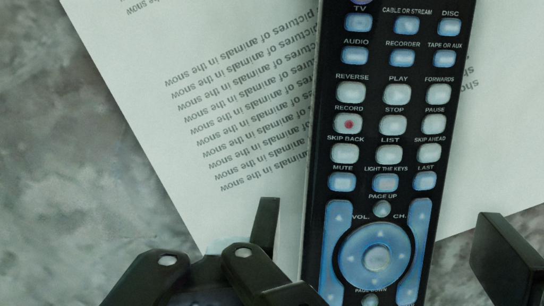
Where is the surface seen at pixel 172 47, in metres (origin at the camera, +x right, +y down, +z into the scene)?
(-0.036, -0.038, 0.166)

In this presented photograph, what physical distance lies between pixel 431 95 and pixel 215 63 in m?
0.075

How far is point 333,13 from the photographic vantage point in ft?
0.438

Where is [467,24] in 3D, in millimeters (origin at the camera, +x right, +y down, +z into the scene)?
(60, -39, 141)

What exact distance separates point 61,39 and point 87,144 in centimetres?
4.1

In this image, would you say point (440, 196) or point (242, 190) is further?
point (242, 190)

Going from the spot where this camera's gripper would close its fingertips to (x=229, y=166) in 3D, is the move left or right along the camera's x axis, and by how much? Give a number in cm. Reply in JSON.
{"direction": "left", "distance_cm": 5.3}

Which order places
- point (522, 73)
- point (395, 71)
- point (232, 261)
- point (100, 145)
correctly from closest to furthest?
1. point (232, 261)
2. point (395, 71)
3. point (522, 73)
4. point (100, 145)

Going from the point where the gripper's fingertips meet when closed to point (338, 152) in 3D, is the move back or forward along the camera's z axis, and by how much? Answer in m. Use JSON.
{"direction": "back", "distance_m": 0.025}

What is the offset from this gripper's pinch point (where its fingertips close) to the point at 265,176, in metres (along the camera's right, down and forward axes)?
(-0.039, -0.016, 0.009)

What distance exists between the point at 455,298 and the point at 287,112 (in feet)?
0.350

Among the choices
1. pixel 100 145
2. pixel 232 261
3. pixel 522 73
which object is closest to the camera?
pixel 232 261

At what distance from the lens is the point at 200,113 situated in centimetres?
17.2

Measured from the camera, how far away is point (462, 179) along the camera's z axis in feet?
0.569

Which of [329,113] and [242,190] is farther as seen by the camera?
[242,190]

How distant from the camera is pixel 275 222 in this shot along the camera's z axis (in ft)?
0.463

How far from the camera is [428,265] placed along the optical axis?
0.544 feet

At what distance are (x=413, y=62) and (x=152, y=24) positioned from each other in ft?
0.297

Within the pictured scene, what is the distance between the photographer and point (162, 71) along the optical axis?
169 millimetres

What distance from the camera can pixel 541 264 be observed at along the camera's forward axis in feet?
0.410

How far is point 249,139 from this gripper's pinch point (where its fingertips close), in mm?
54

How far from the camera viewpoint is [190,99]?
0.561ft

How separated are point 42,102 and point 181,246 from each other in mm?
80

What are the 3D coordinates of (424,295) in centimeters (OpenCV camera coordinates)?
(5.6, 5.2, 17.0)

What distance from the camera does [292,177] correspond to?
17.7 cm

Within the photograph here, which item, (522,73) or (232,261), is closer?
(232,261)

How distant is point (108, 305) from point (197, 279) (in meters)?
0.025
